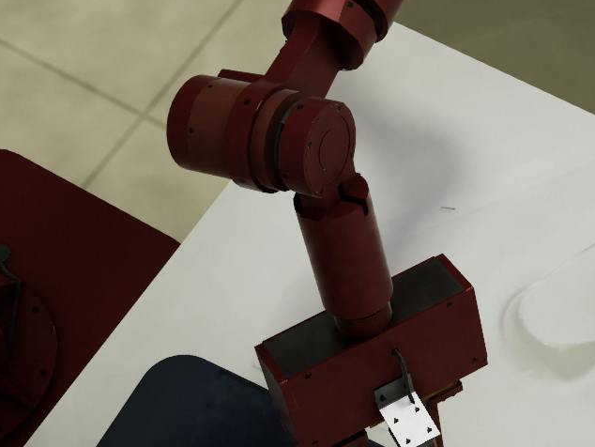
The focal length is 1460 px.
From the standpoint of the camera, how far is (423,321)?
3.088 ft

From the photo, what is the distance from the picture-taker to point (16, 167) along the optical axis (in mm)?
1935

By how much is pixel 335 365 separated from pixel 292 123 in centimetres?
17.6

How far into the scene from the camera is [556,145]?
130.0 centimetres

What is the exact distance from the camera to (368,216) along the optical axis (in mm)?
876

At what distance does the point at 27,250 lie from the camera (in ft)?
6.126

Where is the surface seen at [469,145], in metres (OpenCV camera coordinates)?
(0.154, -0.070, 1.305)

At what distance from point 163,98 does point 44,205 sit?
1.385 ft

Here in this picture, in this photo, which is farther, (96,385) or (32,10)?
(32,10)

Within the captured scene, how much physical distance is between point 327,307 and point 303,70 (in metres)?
0.152

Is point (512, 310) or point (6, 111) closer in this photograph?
point (512, 310)

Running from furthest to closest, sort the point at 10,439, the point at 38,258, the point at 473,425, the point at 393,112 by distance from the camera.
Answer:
the point at 38,258, the point at 10,439, the point at 393,112, the point at 473,425

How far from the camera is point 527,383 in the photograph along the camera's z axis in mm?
1182

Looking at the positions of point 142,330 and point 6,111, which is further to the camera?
point 6,111

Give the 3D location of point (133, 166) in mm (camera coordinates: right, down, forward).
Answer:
(-247, -86, 2205)

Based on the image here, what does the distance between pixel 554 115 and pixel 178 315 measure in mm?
384

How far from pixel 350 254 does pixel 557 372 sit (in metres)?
0.368

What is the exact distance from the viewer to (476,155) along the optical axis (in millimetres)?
1299

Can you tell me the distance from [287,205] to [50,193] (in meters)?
0.700

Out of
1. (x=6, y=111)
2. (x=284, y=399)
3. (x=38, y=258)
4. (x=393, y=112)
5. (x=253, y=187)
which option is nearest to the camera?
(x=253, y=187)

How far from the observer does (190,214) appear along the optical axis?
2.154 metres

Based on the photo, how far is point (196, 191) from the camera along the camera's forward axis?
2.175m

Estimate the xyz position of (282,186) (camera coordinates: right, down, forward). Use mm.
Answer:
(-9, -22, 866)
